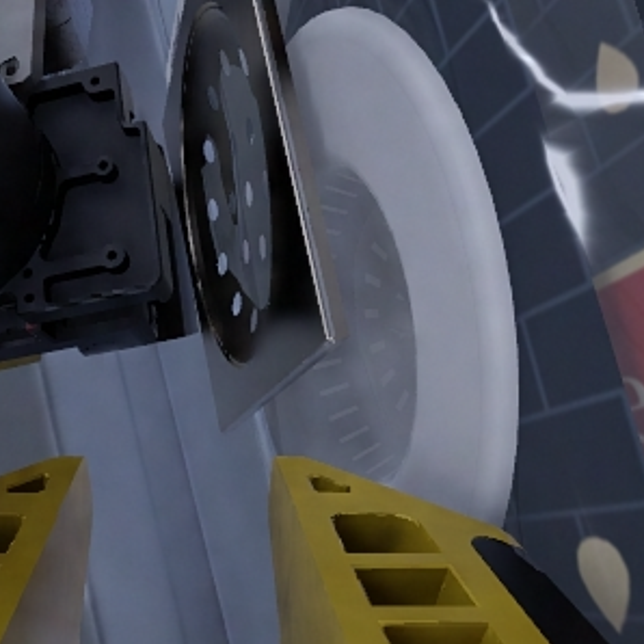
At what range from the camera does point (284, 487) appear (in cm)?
10.7

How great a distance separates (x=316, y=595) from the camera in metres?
0.085

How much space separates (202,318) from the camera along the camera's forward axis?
0.703ft

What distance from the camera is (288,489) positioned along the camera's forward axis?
0.340ft

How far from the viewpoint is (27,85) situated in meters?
0.177

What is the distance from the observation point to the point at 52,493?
0.317 ft

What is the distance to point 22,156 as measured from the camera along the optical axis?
153mm

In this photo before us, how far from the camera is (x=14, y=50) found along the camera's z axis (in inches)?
7.03

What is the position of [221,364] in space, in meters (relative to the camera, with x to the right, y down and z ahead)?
(-0.027, 0.011, 0.198)

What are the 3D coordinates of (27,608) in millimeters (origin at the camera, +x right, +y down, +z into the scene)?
(-32, 31, 76)

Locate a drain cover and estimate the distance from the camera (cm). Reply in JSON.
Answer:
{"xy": [307, 277], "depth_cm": 12.8}
